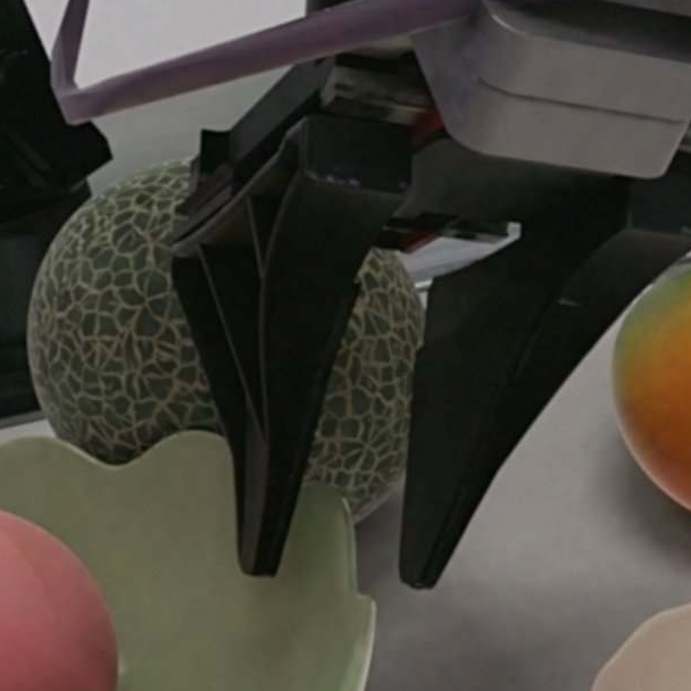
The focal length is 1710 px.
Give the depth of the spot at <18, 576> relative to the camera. About 39.1 cm.
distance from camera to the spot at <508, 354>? About 37.6 cm.
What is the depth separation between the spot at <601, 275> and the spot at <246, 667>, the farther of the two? About 5.8 cm.
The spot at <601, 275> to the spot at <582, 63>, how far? About 9.1 cm.
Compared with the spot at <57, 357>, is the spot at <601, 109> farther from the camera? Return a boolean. False
